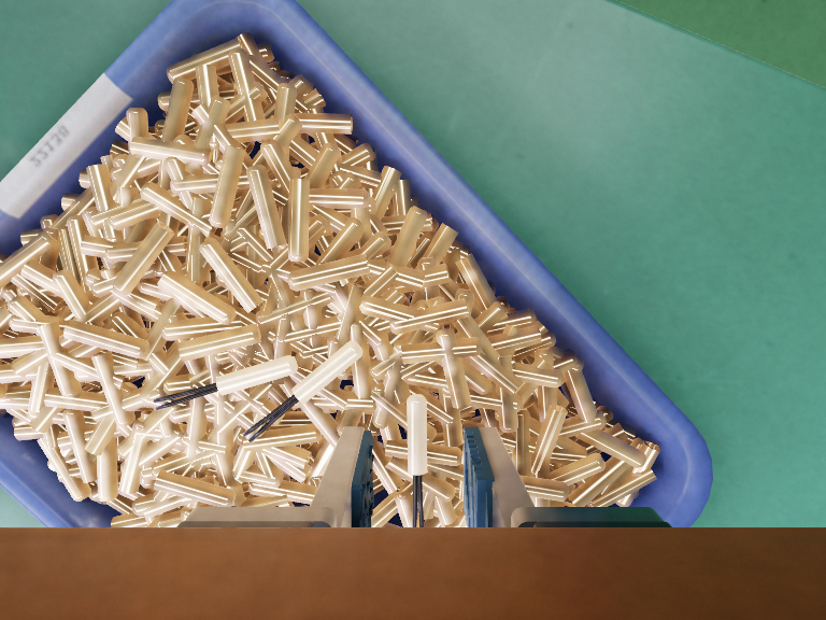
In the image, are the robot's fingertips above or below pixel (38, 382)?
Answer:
Below
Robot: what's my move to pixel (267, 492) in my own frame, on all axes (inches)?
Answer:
Left 2 in / down 0 in / forward 0 in
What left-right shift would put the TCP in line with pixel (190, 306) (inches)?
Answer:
Left 3 in
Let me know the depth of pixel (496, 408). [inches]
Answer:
8 in
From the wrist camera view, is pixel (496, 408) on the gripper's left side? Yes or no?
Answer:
No
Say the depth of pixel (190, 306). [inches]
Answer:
8 in
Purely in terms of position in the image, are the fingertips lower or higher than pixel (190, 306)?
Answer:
Lower
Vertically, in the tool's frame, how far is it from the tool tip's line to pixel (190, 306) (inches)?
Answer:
Up 2 in
